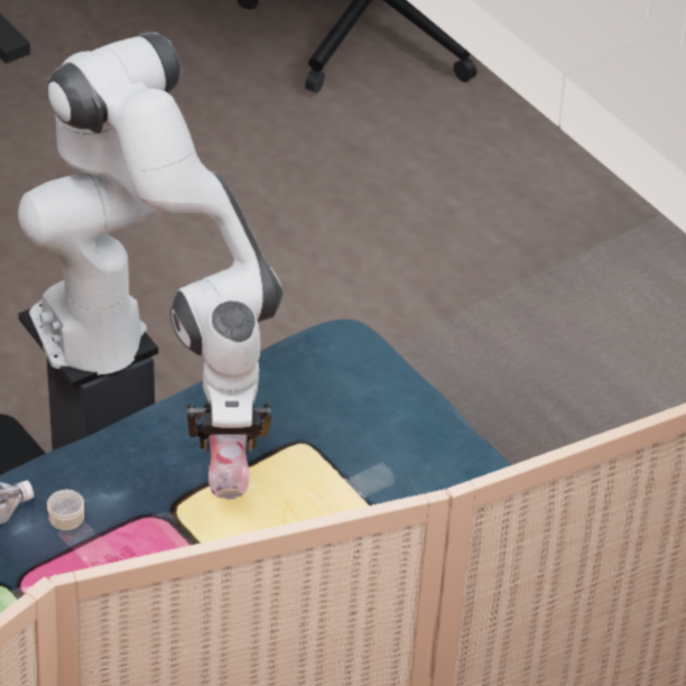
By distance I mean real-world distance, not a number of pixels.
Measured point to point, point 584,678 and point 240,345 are 3.0 ft apart.
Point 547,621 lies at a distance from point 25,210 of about 4.6 ft.
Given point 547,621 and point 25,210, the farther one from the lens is point 25,210.
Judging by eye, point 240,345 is 13.8 ft from the camera.
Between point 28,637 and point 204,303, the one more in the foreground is point 28,637.
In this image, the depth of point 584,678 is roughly 11.7 ft.
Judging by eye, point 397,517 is 10.4 ft from the camera.
